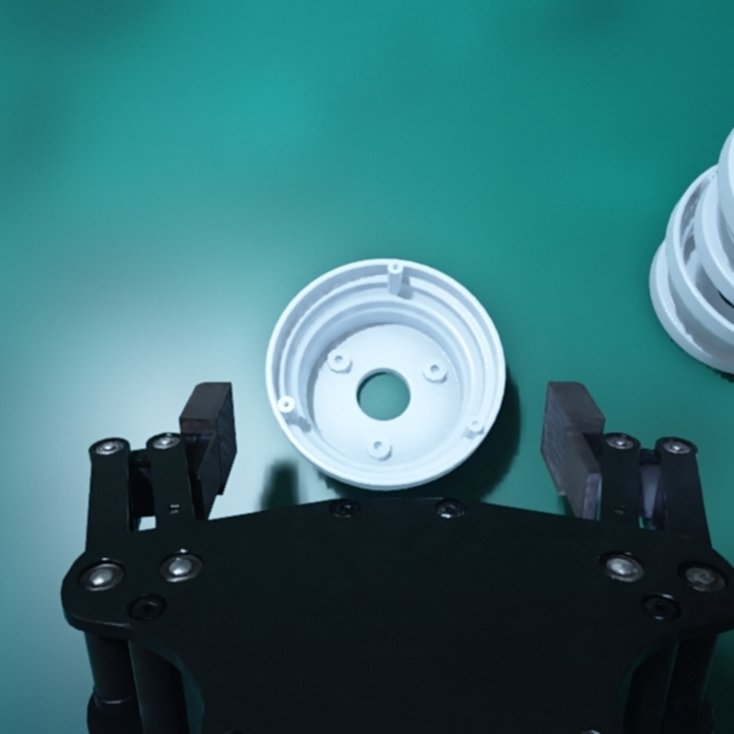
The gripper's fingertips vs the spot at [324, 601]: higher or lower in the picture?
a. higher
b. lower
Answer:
a
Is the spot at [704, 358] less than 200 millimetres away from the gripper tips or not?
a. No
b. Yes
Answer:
b
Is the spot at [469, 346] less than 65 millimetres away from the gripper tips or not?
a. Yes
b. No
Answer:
a
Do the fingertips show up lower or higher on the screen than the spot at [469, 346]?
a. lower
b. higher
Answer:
a
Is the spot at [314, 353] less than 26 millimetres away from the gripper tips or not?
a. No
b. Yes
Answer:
a
